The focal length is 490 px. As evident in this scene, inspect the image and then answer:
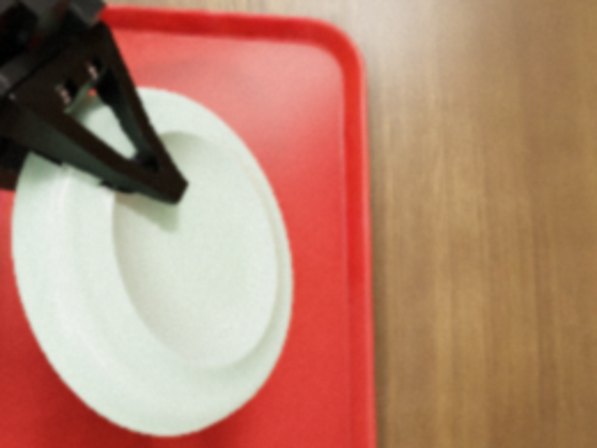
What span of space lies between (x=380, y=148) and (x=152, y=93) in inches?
9.21

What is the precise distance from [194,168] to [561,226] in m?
0.333

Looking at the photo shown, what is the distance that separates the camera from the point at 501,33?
0.478m

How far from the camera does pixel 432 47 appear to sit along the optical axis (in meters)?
0.460

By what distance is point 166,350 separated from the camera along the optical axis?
204 millimetres

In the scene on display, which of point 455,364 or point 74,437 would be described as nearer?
point 74,437

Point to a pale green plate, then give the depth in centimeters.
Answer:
(143,269), 20.5 centimeters

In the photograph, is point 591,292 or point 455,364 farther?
point 591,292

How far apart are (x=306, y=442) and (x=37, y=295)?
0.251 meters

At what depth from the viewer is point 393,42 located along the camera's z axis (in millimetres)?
453

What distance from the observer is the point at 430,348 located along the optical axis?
397mm

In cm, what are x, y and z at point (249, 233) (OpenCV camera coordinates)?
(-3.1, 0.6, 28.0)

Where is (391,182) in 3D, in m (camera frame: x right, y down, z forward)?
(0.072, -0.033, 0.422)

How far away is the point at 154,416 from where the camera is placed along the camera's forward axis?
200mm

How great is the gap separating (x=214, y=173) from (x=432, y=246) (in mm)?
220

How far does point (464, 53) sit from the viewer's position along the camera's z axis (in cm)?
46.5

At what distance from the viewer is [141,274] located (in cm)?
20.4
